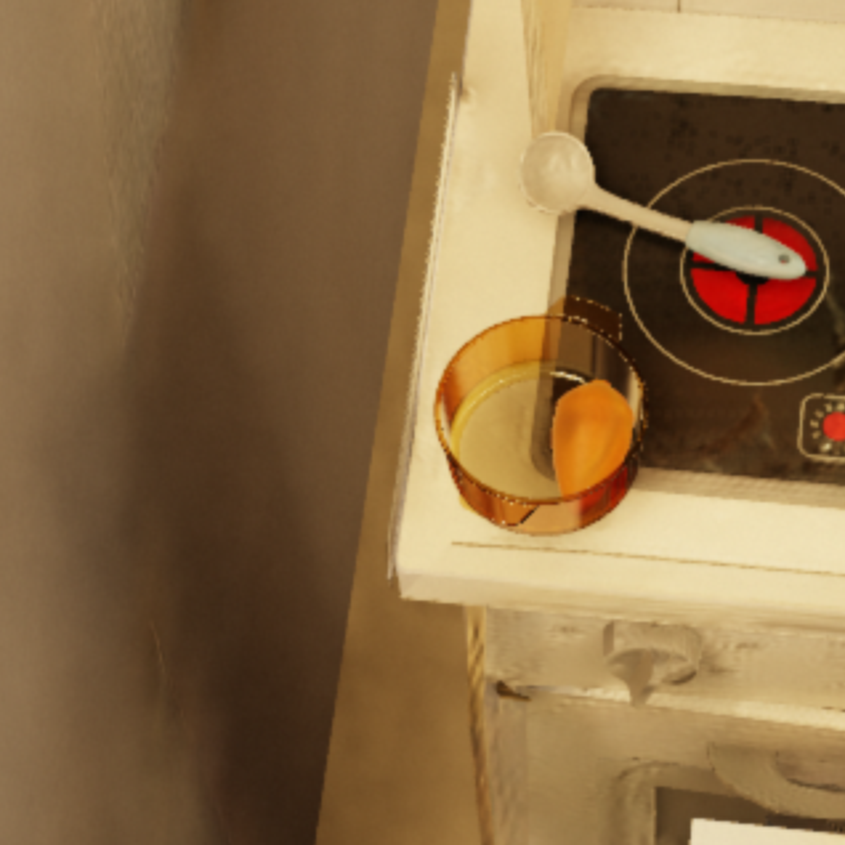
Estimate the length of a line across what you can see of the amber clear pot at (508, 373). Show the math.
Actual size: about 8.9 cm
Edge pixels: (507, 321), (584, 528)
Size in the image = sqrt((584 - 507)^2 + (528 - 321)^2) = 221 px
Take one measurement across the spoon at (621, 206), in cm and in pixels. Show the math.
Actual size: about 11.1 cm
Edge pixels: (521, 155), (755, 276)
Size in the image = sqrt((755 - 521)^2 + (276 - 155)^2) = 263 px
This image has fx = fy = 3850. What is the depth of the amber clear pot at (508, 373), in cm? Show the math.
Distance from the camera = focal length * actual size / size in the image = 3850 * 8.9 / 221 = 155.0 cm
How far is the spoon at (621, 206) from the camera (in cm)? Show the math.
Distance from the camera = focal length * actual size / size in the image = 3850 * 11.1 / 263 = 162.5 cm
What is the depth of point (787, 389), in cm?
156.5
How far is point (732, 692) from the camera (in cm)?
161.5
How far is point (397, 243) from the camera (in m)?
2.389
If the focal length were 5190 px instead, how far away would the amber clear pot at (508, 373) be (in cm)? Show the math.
Distance from the camera = focal length * actual size / size in the image = 5190 * 8.9 / 221 = 209.0 cm
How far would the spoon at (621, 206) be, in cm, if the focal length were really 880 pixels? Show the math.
Distance from the camera = focal length * actual size / size in the image = 880 * 11.1 / 263 = 37.1 cm
